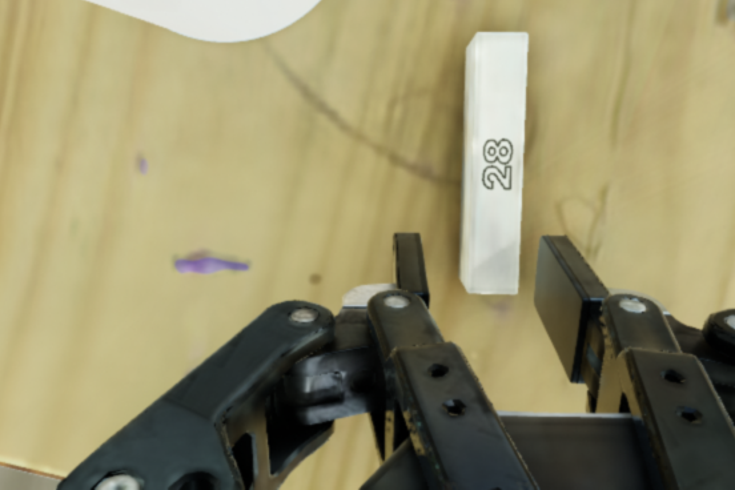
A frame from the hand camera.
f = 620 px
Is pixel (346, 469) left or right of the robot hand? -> left
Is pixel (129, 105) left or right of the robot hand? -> left
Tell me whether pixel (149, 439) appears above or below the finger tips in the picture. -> below
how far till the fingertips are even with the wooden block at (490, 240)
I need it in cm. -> 1.1
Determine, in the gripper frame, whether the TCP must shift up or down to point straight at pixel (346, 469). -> down
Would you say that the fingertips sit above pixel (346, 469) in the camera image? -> yes
